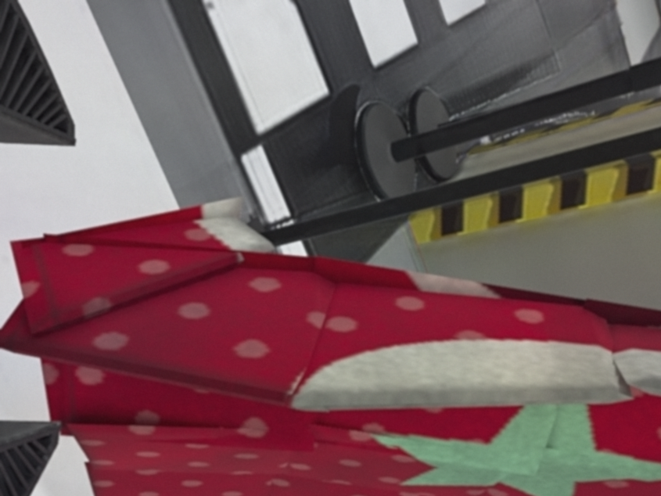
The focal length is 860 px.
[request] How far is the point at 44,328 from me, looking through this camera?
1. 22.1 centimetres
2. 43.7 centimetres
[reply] 1
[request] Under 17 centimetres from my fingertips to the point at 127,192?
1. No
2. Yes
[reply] 1
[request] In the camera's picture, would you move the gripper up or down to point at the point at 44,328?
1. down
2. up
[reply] 1
